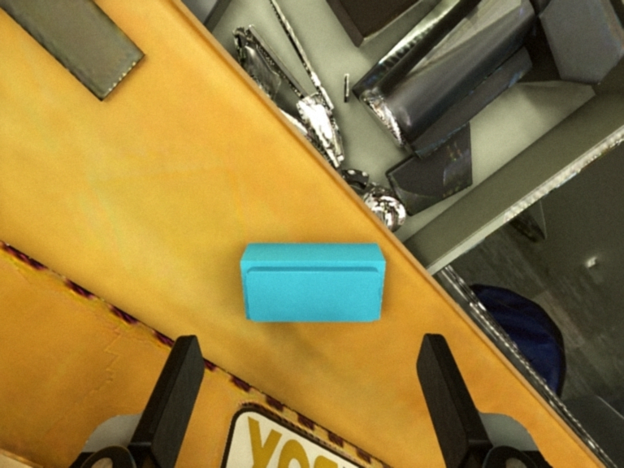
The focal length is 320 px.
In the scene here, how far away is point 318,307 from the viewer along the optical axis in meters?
0.143

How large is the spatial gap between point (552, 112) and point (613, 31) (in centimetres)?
7.9

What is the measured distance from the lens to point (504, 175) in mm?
287

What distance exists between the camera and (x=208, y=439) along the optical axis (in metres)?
0.153

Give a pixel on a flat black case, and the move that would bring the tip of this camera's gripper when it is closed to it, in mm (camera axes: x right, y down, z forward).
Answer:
[332,6], offset (16, -207, 107)

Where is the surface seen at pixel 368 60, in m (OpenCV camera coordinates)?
(0.047, -0.145, 0.265)

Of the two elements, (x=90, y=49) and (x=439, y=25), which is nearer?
(x=90, y=49)

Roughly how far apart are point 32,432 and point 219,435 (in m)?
0.076

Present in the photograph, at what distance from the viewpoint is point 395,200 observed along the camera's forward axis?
0.260 m

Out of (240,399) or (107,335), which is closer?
(107,335)

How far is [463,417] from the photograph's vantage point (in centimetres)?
8.7

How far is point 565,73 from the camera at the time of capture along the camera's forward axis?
0.217m

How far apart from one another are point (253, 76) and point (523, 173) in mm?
238

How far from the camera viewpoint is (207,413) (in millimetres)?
163

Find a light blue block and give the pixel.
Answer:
(283, 284)

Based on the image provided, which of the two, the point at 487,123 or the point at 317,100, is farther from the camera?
the point at 487,123

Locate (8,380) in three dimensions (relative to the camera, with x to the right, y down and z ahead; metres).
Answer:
(-0.114, 0.055, 0.119)

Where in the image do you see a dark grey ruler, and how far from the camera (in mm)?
(101, 49), 122 mm

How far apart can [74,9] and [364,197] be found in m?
0.223

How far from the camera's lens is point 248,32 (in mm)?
239
